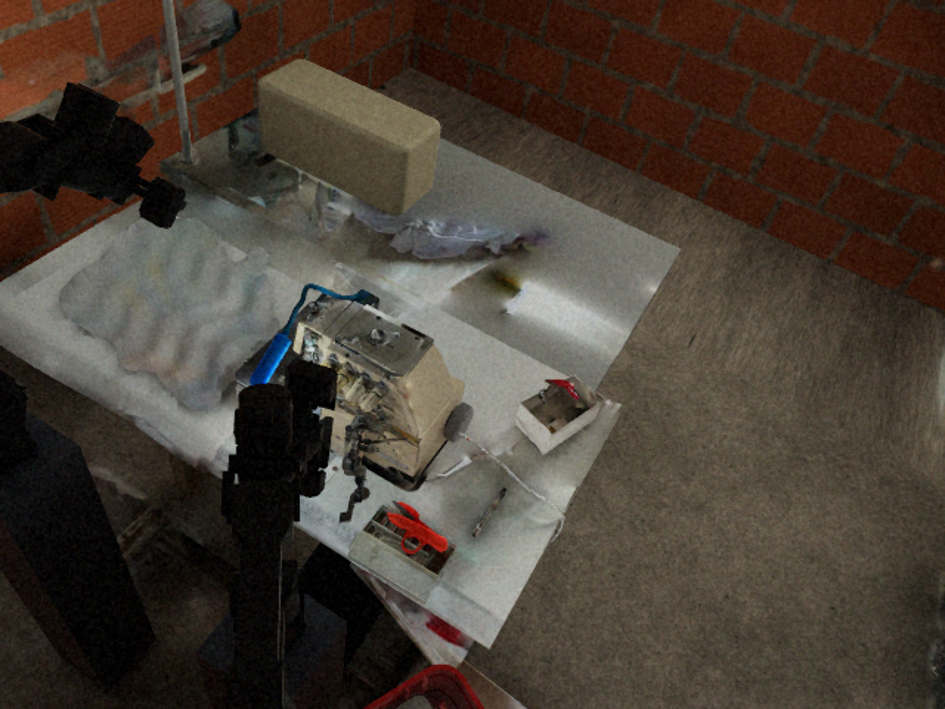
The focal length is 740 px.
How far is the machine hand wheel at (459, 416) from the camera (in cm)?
116.5
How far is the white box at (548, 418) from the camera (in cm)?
135.8
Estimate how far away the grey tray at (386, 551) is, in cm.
112.7
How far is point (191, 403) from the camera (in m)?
1.200
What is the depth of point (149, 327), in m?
1.300
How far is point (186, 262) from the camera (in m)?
1.424
